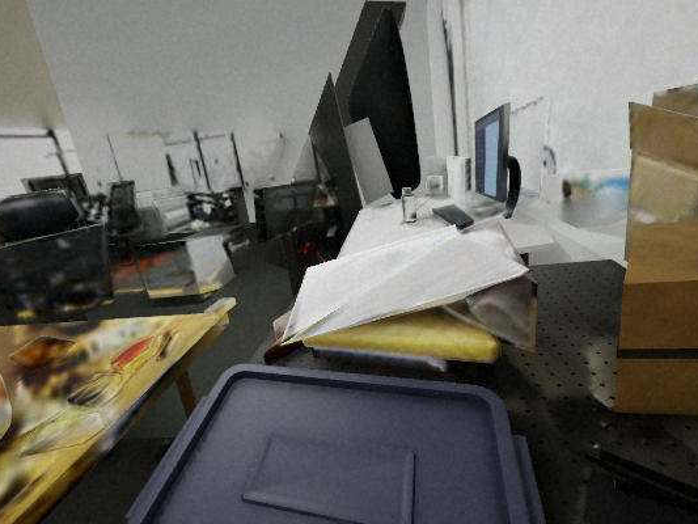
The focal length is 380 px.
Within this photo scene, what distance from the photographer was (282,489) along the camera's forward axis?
0.364 m

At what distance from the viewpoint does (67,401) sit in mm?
726

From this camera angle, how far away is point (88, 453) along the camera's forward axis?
1.929 ft

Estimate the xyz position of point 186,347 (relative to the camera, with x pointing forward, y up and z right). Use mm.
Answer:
(882, -204, -385)

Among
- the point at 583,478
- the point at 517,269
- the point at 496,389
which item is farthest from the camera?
the point at 496,389

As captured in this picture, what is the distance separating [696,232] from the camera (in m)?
0.529

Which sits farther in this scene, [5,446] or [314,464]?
[5,446]

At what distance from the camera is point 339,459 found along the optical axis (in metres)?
0.387

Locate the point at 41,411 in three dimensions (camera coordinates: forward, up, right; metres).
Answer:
(0.702, -0.290, -0.593)

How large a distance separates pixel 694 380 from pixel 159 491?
0.566 metres

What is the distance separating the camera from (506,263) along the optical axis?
1.597 feet

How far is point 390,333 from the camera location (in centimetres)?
53.6

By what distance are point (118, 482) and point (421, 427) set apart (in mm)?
1661

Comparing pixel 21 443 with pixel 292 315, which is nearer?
pixel 292 315

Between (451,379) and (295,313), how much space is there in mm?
243

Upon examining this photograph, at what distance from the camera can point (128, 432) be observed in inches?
70.67

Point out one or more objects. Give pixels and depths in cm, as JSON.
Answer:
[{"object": "packing paper", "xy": [334, 307], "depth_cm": 51.6}]

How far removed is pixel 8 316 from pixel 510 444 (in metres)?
2.020
